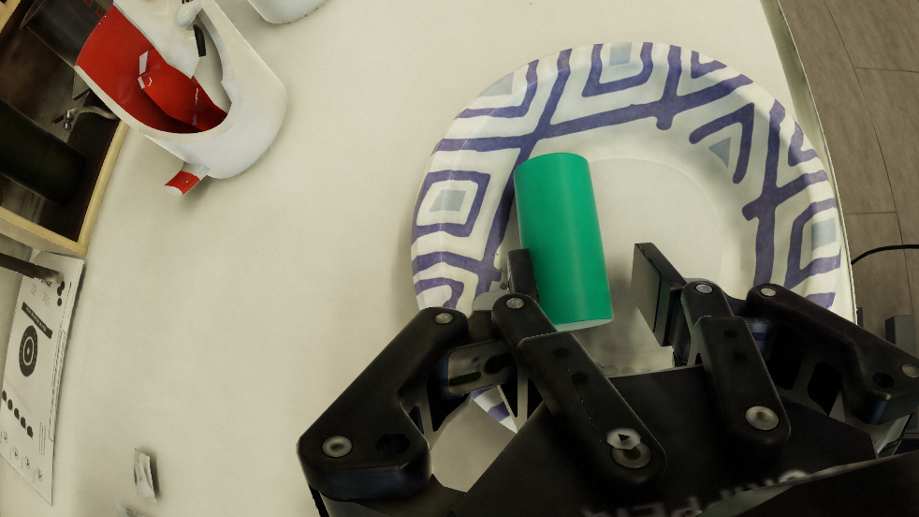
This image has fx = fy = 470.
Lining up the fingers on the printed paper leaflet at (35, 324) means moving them 41.3 centimeters to the left and 10.1 centimeters down.
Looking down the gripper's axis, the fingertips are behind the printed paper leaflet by 6.8 centimeters.
